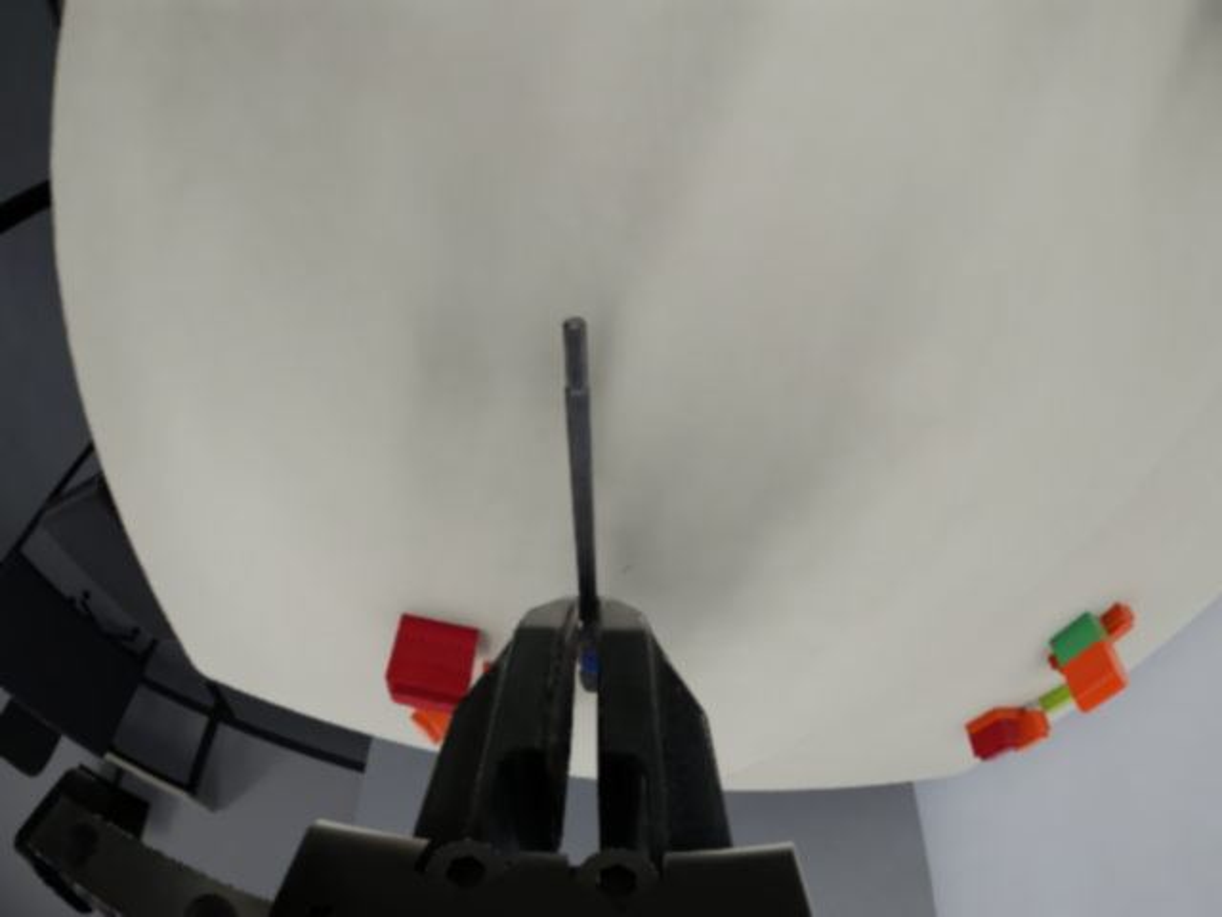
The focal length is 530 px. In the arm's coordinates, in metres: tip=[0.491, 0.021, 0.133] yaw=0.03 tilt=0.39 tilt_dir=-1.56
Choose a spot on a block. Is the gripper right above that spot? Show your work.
Block: pixel (986, 728)
Where the gripper would land: (594, 473)
Error right in the picture ≈ 0.294 m
Error up in the picture ≈ -0.259 m
Picture right, in the arm's axes = (cos(yaw), sin(yaw)) = (cos(0.03), sin(0.03)) = (1.000, 0.030)
Picture up, in the arm's axes = (-sin(yaw), cos(yaw)) = (-0.030, 1.000)
Move = error right × picture right + error up × picture up = 0.294 × (1.000, 0.030) + (-0.259) × (-0.030, 1.000) = (0.302, -0.250) m
New position = tip + move = (0.491, 0.021) + (0.302, -0.250) = (0.793, -0.229) m
Distance to move = √(0.302² + (-0.250)²) = 0.392 m
Lined up (within 0.02 m)? 0.392 ≥ 0.02, so no
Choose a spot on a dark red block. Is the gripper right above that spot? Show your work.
Dark red block: pixel (440, 650)
Where the gripper would land: (594, 473)
Error right in the picture ≈ -0.059 m
Error up in the picture ≈ -0.079 m
Picture right, in the arm's axes = (cos(yaw), sin(yaw)) = (cos(0.03), sin(0.03)) = (1.000, 0.030)
Picture up, in the arm's axes = (-sin(yaw), cos(yaw)) = (-0.030, 1.000)
Move = error right × picture right + error up × picture up = -0.059 × (1.000, 0.030) + (-0.079) × (-0.030, 1.000) = (-0.057, -0.081) m
New position = tip + move = (0.491, 0.021) + (-0.057, -0.081) = (0.434, -0.060) m
Distance to move = √((-0.057)² + (-0.081)²) = 0.099 m
Lined up (within 0.02 m)? 0.099 ≥ 0.02, so no
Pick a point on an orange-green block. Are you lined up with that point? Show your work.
Orange-green block: pixel (1100, 677)
Where the gripper would land: (594, 473)
Error right in the picture ≈ 0.280 m
Error up in the picture ≈ -0.120 m
Picture right, in the arm's axes = (cos(yaw), sin(yaw)) = (cos(0.03), sin(0.03)) = (1.000, 0.030)
Picture up, in the arm's axes = (-sin(yaw), cos(yaw)) = (-0.030, 1.000)
Move = error right × picture right + error up × picture up = 0.280 × (1.000, 0.030) + (-0.120) × (-0.030, 1.000) = (0.284, -0.112) m
New position = tip + move = (0.491, 0.021) + (0.284, -0.112) = (0.775, -0.091) m
Distance to move = √(0.284² + (-0.112)²) = 0.305 m
Lined up (within 0.02 m)? 0.305 ≥ 0.02, so no
